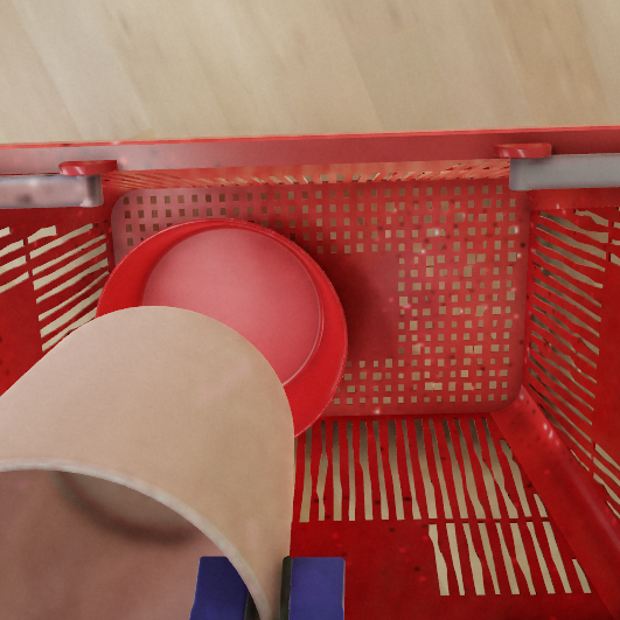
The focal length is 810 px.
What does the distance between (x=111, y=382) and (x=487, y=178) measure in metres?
0.275

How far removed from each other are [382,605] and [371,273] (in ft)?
0.538

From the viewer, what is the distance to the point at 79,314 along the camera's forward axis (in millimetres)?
382

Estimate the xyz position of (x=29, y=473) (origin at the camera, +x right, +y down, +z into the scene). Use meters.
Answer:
(-0.079, 0.046, 0.229)

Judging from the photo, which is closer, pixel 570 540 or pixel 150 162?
pixel 150 162

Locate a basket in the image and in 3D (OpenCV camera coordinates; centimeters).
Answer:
[36, 190], at (-8.6, -3.7, 25.5)

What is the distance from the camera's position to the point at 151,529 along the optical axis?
247 mm

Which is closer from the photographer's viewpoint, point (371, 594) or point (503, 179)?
point (371, 594)

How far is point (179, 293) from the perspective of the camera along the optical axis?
16.33 inches

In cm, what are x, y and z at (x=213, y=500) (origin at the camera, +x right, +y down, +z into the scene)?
(-1.7, 3.4, 14.3)

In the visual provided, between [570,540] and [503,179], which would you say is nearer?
[570,540]

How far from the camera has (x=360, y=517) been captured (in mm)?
370

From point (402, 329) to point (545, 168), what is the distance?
0.604 ft

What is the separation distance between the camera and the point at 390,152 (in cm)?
25.8

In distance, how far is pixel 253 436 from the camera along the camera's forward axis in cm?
17.9

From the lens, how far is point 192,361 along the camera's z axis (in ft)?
0.620

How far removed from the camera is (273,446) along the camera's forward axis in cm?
18.8
